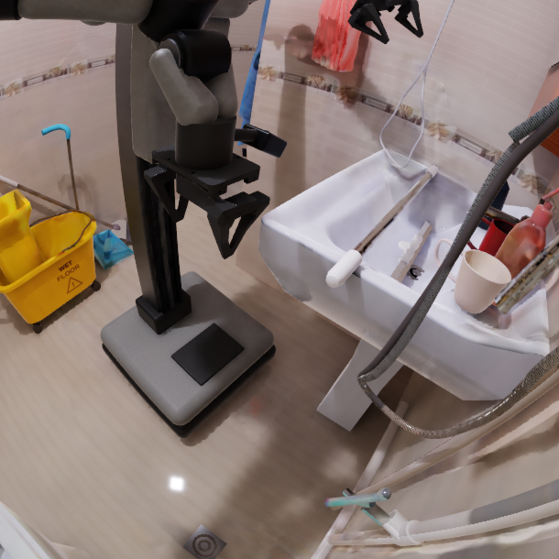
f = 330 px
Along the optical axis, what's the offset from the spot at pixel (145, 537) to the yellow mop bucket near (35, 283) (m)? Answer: The yellow mop bucket near (35, 283) is more remote from the camera than the spot at pixel (145, 537) by 0.329 m.
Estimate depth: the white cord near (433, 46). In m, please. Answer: From where the picture was taken, the white cord near (433, 46) is about 0.613 m away.
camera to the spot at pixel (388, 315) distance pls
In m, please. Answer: The distance between the lens and the spot at pixel (388, 315) is 0.448 m.
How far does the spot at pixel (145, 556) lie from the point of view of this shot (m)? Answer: From the viewpoint of this photo, the spot at pixel (145, 556) is 0.670 m away.
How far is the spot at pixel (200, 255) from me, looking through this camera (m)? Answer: From where the picture was taken, the spot at pixel (200, 255) is about 1.656 m away.
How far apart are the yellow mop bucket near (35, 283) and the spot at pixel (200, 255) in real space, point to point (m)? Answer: Straight-line distance, the yellow mop bucket near (35, 283) to the spot at pixel (200, 255): 0.838 m.
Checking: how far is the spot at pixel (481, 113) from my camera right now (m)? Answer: From the viewpoint of this photo, the spot at pixel (481, 113) is 0.673 m away.
